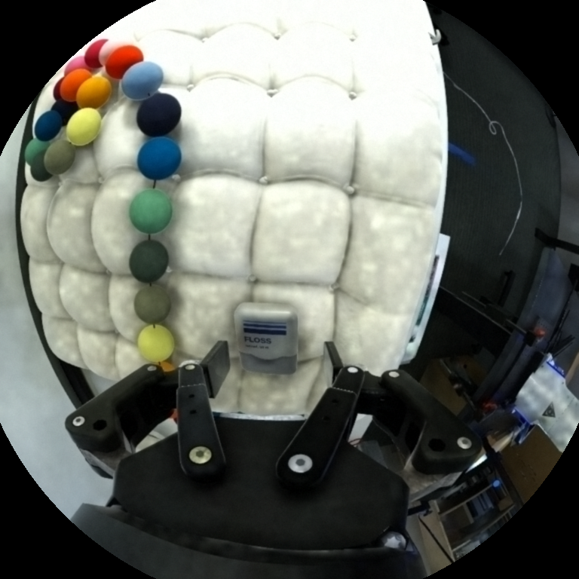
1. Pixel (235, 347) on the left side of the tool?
Yes.
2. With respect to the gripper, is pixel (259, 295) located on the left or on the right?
Left.
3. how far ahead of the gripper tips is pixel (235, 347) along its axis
1.5 cm.
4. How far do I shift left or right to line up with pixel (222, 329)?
Left: 3.8 cm.
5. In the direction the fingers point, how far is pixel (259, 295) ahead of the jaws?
1.0 cm.
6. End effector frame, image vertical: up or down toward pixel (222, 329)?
Up.
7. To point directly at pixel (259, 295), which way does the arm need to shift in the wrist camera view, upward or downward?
Up.
